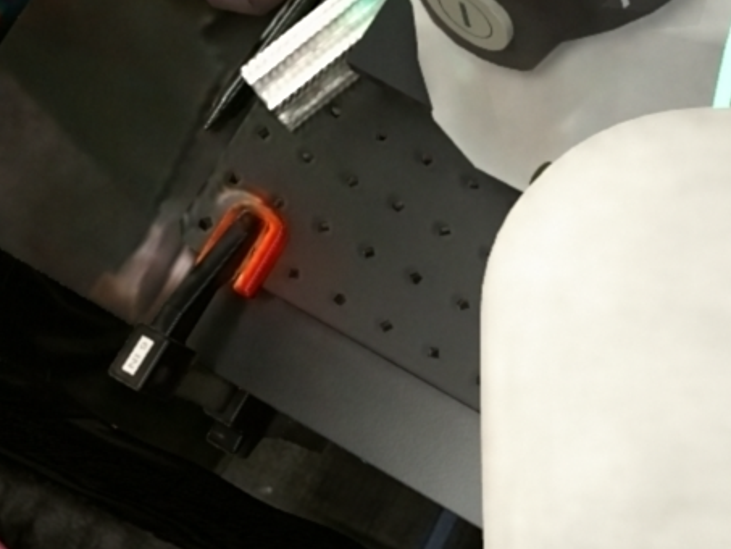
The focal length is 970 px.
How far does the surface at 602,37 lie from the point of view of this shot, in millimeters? 313
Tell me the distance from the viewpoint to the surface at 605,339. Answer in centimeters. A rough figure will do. 14
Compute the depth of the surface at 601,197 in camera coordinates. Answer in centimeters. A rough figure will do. 15
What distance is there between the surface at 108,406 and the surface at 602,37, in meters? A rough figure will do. 1.27
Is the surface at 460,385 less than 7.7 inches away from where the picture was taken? no
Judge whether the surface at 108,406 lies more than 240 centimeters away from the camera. no
